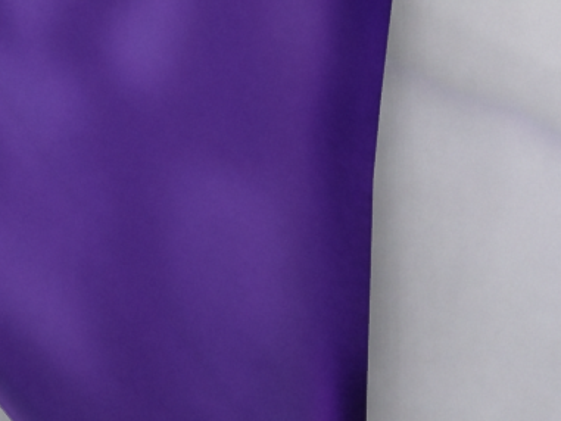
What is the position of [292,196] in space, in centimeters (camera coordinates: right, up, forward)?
(0.2, 0.2, 12.8)

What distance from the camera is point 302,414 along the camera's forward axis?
0.420 ft

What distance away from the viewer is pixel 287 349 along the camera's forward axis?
5.06 inches

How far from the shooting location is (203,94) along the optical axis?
132mm

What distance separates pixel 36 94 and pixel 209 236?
3.5 centimetres

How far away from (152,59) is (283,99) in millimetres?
21

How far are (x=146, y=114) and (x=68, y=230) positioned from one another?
0.071 feet

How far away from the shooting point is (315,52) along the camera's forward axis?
0.128 meters

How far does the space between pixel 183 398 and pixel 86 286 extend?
0.074 feet

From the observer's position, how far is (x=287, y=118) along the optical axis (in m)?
0.129

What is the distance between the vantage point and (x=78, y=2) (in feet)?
0.448

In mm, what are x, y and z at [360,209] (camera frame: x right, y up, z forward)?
(11, 0, 126)

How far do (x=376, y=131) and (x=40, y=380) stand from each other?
0.063 meters

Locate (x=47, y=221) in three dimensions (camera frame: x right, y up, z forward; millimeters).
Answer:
(-36, -2, 138)

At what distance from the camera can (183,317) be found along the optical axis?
0.133 metres

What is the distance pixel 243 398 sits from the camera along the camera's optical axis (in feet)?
0.430

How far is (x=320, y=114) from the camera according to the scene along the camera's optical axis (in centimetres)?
12.8
